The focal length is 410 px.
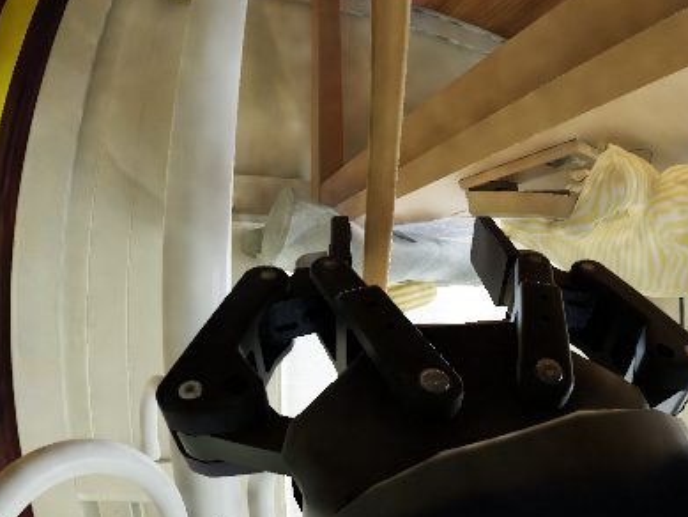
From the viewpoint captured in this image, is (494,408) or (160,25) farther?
(160,25)

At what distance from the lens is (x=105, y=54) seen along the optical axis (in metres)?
0.74

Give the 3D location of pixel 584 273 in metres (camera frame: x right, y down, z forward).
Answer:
(0.077, 0.005, 0.116)

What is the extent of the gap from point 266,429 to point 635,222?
0.33 metres

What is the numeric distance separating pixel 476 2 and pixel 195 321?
1.25 m

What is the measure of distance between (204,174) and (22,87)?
872 millimetres

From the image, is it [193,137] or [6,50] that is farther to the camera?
[6,50]

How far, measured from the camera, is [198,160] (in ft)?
0.65

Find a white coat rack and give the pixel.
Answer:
[190,208]

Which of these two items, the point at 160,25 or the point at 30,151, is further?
the point at 160,25

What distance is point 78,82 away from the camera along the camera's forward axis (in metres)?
0.69

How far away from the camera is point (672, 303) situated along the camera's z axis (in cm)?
135.7

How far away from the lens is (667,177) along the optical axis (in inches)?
10.05

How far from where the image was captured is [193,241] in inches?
7.63

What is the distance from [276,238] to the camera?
610 mm

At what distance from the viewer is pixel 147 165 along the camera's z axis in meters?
0.76

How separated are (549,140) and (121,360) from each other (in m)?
0.78

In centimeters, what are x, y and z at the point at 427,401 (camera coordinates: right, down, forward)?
(1.5, 2.6, 7.1)
